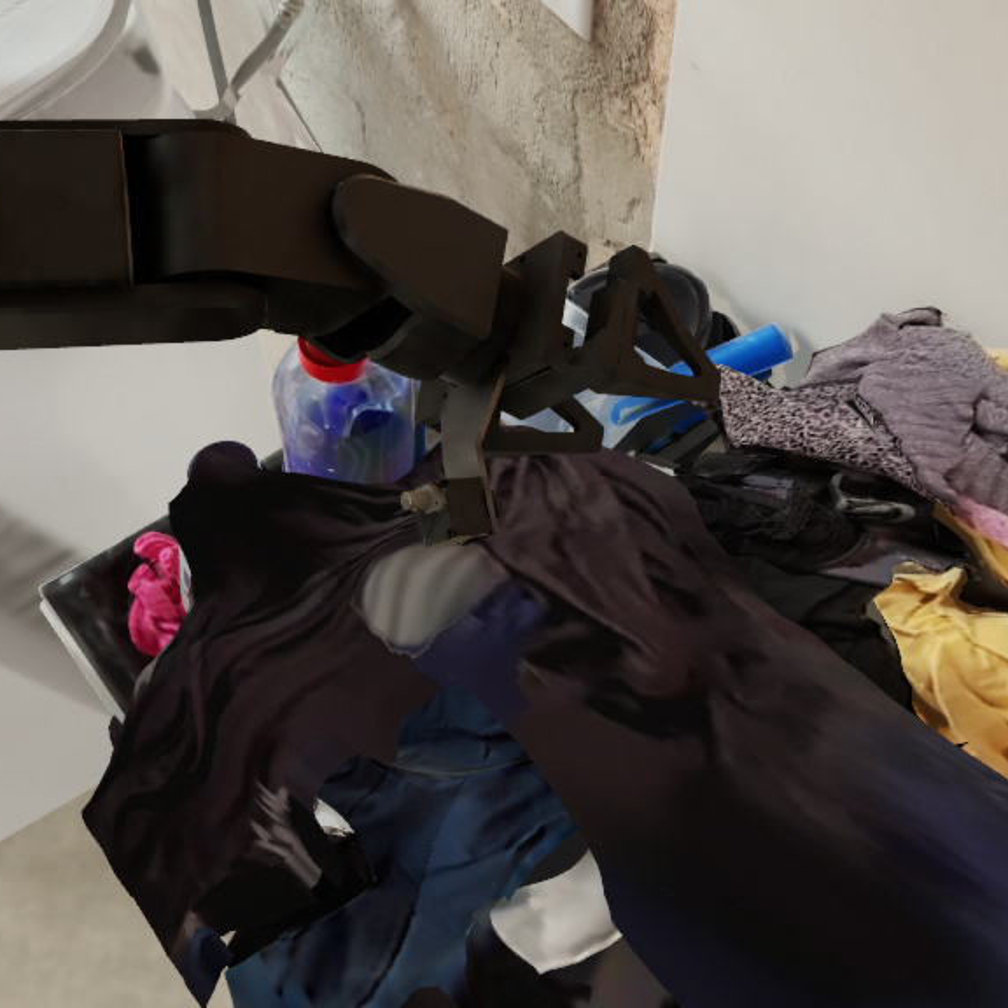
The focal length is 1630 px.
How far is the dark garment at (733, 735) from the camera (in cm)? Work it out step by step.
Real size ≈ 15.3 cm
Endpoints: (603, 871), (824, 642)
Size in the image = √((824 − 603)² + (871 − 642)²) = 318 px
Depth = focal length × real size / size in the image = 1630 × 15.3 / 318 = 78.4 cm
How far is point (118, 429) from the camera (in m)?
1.467
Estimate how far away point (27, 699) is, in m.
1.690
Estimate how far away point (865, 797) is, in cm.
77.2
